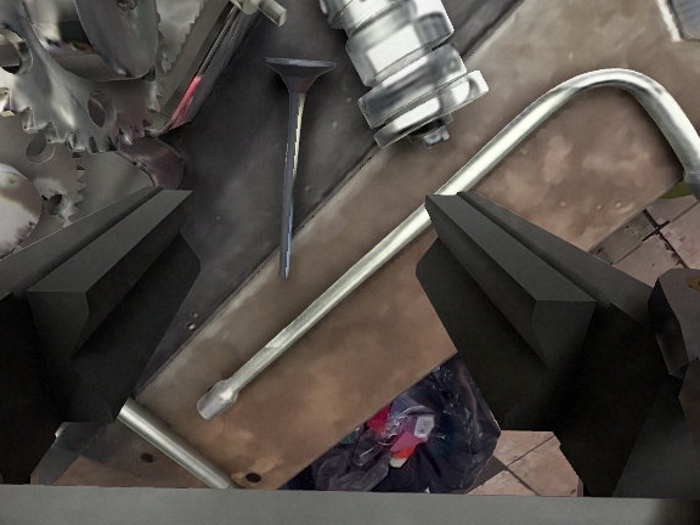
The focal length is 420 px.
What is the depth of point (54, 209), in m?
0.15
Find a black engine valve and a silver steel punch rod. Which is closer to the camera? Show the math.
Black engine valve: at (298, 69), depth ~ 14.1 cm
Silver steel punch rod: at (152, 432), depth ~ 22.1 cm
Compare the depths: 14.1 < 22.1
Closer to the camera: black engine valve
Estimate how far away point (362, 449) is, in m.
1.04
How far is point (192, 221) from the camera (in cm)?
18.8
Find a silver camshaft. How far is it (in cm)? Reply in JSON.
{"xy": [419, 95], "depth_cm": 13.3}
